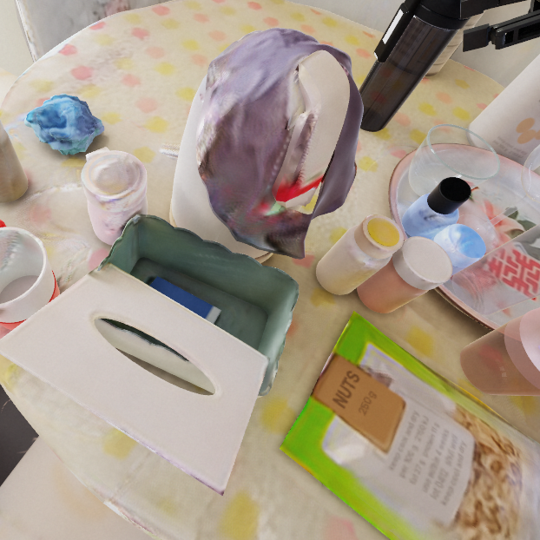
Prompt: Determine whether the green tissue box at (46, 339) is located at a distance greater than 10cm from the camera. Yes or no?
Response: Yes

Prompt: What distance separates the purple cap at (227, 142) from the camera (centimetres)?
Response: 25.6cm

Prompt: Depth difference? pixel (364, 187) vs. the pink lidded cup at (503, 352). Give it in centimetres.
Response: 14.7cm

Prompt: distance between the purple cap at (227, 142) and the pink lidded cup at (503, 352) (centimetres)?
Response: 33.0cm

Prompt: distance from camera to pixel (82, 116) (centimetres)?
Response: 38.8cm

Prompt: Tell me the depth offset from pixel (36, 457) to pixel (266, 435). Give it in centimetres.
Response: -52.1cm

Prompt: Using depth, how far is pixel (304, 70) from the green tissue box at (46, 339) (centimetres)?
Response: 25.1cm

